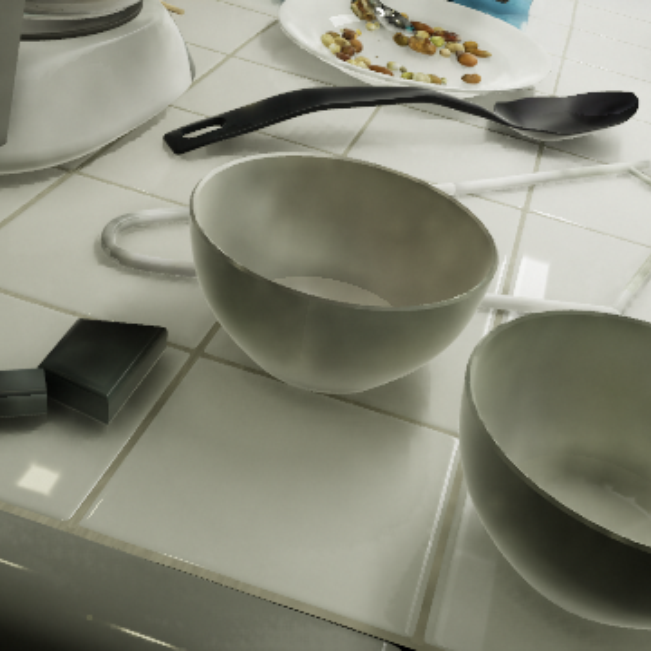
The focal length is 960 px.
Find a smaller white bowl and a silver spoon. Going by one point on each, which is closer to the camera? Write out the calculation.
Smaller white bowl: pixel (353, 308), depth ≈ 32.1 cm
Silver spoon: pixel (395, 26), depth ≈ 76.7 cm
Compare the depths: 32.1 < 76.7
Closer: smaller white bowl
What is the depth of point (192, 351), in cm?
38.1
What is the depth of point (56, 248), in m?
0.421
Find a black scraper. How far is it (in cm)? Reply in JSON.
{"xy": [87, 358], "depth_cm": 33.8}
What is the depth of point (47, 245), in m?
0.422
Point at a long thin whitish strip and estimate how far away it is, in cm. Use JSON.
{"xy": [501, 301], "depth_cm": 45.2}
